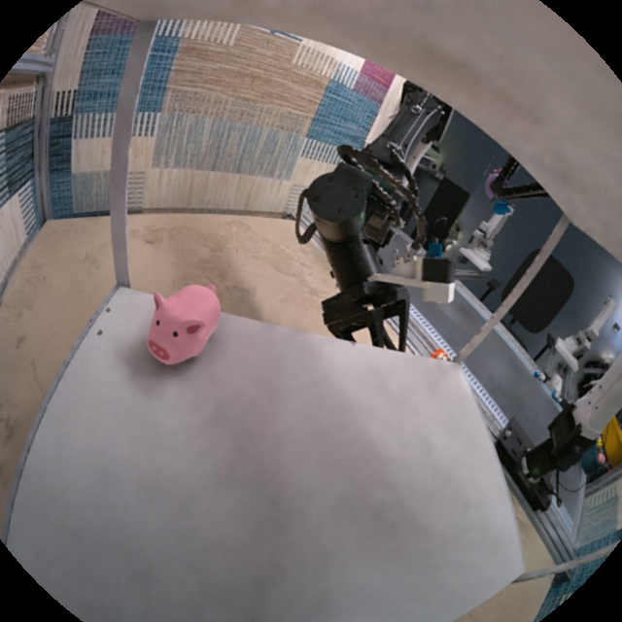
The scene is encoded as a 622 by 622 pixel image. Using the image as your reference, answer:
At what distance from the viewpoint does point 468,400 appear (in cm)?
18.4

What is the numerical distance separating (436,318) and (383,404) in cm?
54.8

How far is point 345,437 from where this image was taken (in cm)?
13.0

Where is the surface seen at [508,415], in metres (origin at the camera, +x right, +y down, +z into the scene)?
(0.437, 0.231, 0.442)

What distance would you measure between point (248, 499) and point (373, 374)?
0.113 m

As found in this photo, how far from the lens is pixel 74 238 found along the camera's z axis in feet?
1.228

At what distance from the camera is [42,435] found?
0.217 ft

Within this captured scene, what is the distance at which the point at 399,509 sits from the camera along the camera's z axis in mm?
105

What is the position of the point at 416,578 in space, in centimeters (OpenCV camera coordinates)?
(5.1, 13.1, 7.5)

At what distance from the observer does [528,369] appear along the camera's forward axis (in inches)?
25.05

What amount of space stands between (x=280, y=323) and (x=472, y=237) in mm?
923

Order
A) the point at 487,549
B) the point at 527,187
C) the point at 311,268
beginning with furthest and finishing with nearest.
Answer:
the point at 311,268, the point at 527,187, the point at 487,549

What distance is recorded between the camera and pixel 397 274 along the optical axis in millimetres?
283

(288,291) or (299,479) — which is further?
(288,291)

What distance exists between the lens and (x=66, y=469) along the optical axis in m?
0.064

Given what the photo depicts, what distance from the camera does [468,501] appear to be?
11.4 centimetres

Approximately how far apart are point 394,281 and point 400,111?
0.277m

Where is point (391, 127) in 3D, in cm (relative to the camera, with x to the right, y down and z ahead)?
(11.4, -26.2, 30.5)

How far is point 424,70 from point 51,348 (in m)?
0.432

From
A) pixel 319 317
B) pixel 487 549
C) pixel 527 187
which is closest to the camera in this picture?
pixel 487 549

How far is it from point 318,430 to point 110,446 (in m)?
0.103

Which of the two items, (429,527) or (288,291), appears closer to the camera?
(429,527)

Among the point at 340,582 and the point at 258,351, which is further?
the point at 258,351
